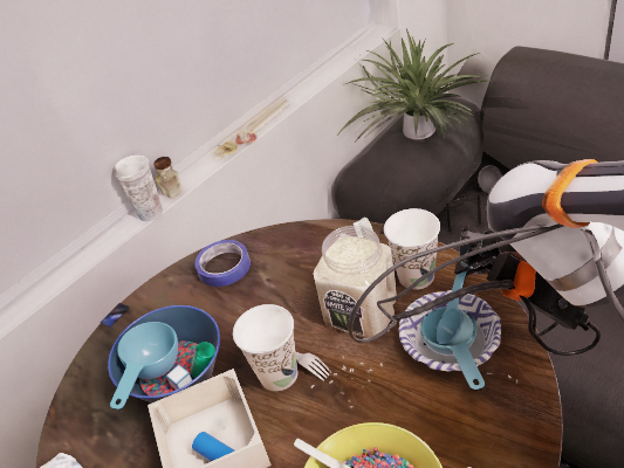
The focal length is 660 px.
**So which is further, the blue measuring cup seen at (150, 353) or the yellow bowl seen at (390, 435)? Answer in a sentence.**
Of the pair the blue measuring cup seen at (150, 353) and the yellow bowl seen at (390, 435), the one farther out is the blue measuring cup.

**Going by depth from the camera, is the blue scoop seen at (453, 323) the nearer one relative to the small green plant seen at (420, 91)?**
Yes.

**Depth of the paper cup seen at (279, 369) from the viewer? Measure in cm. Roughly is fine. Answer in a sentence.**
Along the camera's viewing axis, the paper cup seen at (279, 369) is 94 cm out.

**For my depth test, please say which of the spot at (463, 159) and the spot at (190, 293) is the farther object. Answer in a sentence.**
As for the spot at (463, 159) and the spot at (190, 293), the farther away is the spot at (463, 159).

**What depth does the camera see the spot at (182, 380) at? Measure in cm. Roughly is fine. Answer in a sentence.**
The z-distance from the camera to the spot at (182, 380) is 98 cm.

